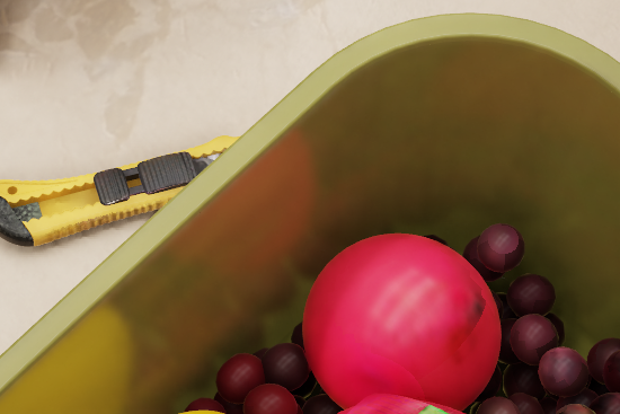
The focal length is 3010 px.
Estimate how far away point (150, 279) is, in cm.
102.0
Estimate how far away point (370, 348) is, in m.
1.08
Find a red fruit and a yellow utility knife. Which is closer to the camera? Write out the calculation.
Red fruit: pixel (363, 305), depth ~ 107.9 cm
Yellow utility knife: pixel (150, 179), depth ~ 118.8 cm
Compare the depths: 107.9 < 118.8
Closer to the camera: red fruit
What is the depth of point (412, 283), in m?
1.08
